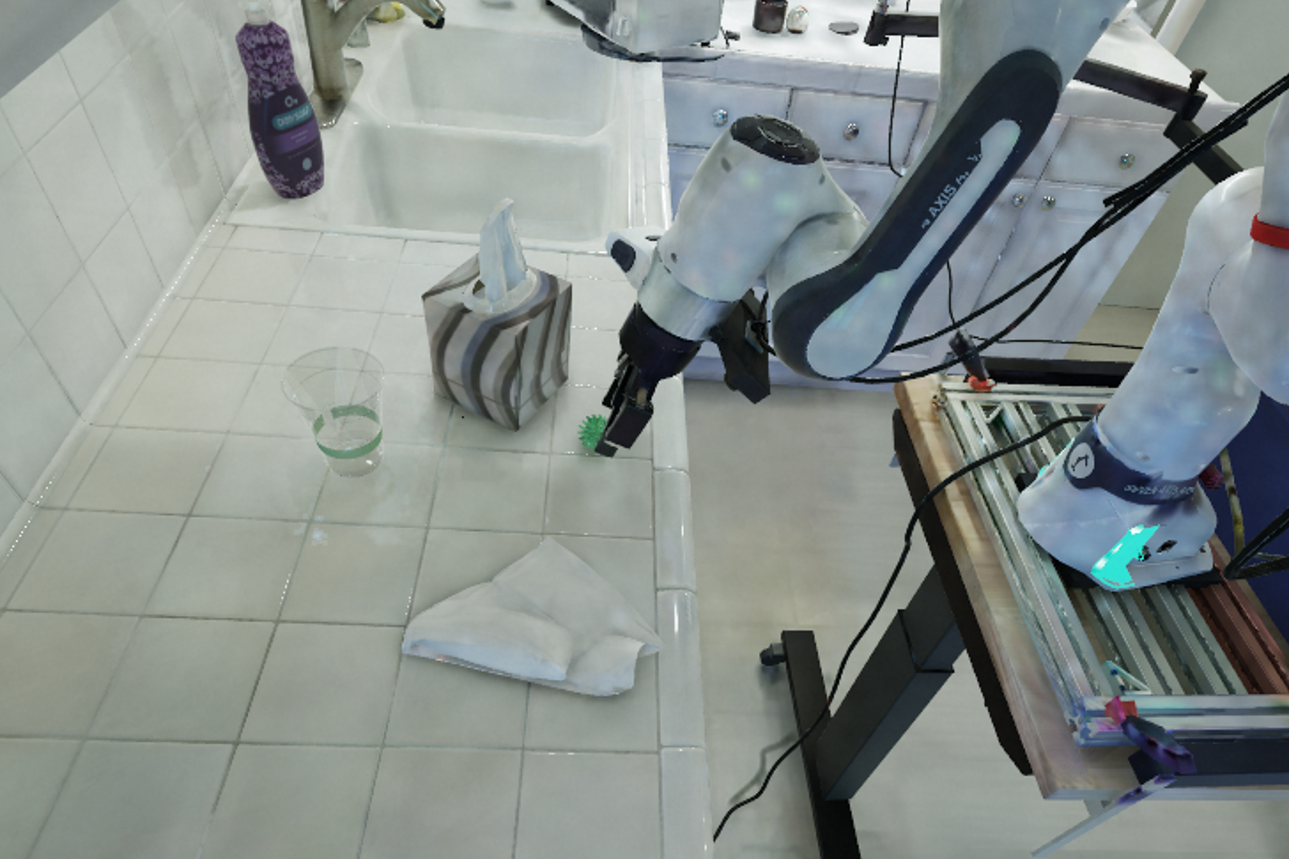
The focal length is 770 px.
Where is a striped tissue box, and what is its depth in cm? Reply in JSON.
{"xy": [487, 353], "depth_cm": 78.7}
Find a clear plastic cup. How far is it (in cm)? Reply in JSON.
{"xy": [349, 433], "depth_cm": 72.9}
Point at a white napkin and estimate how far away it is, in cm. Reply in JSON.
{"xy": [500, 619], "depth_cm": 66.9}
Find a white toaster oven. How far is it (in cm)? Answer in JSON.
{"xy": [673, 0], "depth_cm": 148.7}
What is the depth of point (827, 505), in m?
2.081
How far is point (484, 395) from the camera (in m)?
0.833
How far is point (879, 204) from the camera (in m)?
1.900
